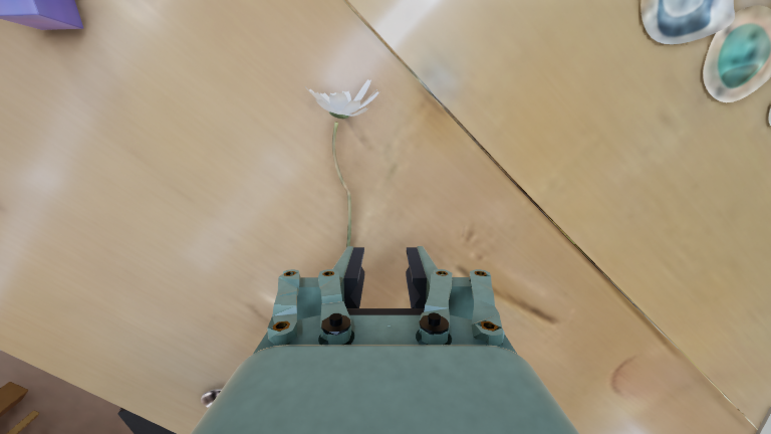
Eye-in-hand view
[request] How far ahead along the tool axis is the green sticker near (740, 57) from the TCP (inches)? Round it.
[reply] 2 inches in the pointing direction.
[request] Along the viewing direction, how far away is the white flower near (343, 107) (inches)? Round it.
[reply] Close to 7 inches.
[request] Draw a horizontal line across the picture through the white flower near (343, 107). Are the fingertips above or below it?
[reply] The fingertips appear below the white flower near (343, 107) in the picture.
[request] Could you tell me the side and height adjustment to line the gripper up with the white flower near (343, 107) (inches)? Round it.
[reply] Roughly 1 inch left and 4 inches up.
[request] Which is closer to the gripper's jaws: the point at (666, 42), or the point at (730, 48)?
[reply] Pretty sure it's the point at (666, 42).
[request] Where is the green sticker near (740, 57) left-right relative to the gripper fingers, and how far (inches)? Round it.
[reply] Close to 11 inches right.
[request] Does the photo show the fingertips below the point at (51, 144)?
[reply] Yes.
